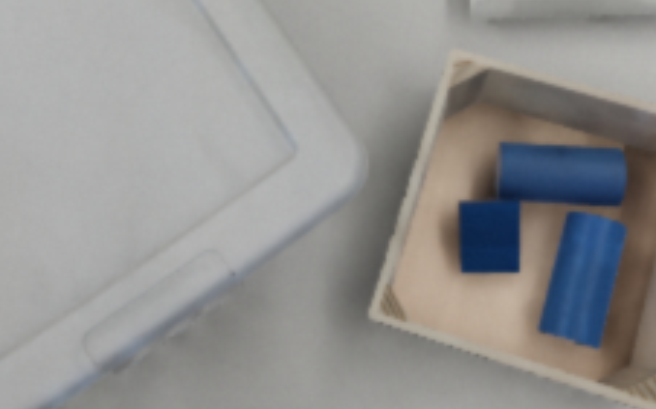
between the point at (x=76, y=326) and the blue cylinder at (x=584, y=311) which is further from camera The blue cylinder at (x=584, y=311)
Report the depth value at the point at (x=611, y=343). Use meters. About 0.402m
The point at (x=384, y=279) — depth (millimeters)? About 359mm
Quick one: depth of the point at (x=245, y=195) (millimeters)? About 315mm
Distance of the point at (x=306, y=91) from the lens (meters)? About 0.318m
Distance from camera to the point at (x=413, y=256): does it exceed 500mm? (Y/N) N
